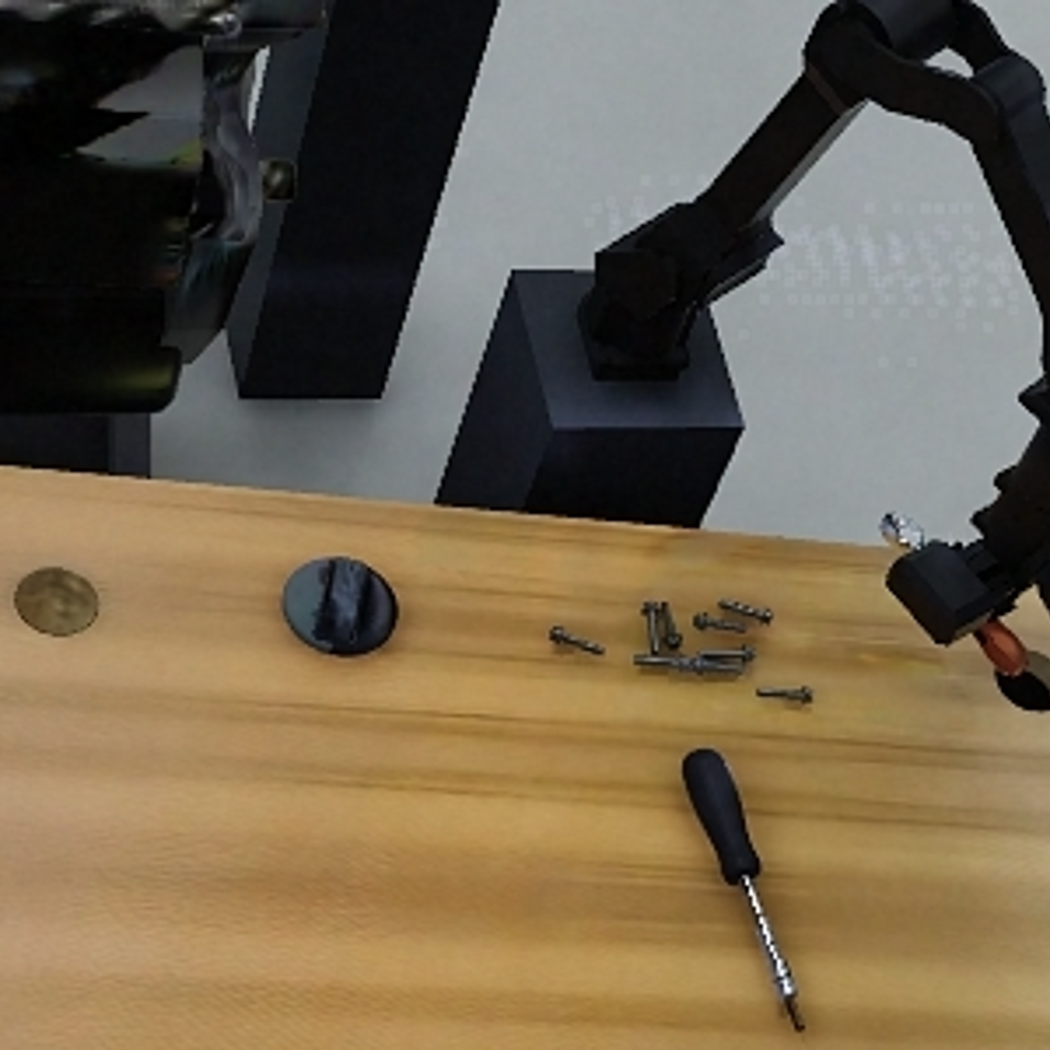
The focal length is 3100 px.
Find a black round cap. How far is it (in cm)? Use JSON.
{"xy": [323, 596], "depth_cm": 194.7}
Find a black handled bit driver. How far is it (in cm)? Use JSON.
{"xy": [736, 859], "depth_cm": 193.0}
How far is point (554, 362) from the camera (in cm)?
213.1
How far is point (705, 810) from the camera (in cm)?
194.4
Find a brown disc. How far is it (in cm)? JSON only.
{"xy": [57, 607], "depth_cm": 190.1}
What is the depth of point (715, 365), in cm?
217.4
